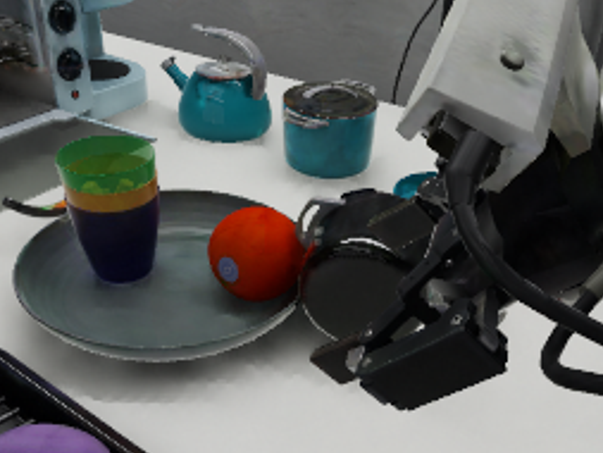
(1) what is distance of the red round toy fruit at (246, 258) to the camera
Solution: around 631 mm
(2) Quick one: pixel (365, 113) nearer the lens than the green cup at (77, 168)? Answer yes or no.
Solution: no
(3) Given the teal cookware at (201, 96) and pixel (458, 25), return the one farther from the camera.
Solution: the teal cookware at (201, 96)
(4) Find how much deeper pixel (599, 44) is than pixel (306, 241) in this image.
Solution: around 700 mm
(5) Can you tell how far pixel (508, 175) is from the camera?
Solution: around 201 mm
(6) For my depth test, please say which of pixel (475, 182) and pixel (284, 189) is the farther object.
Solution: pixel (284, 189)
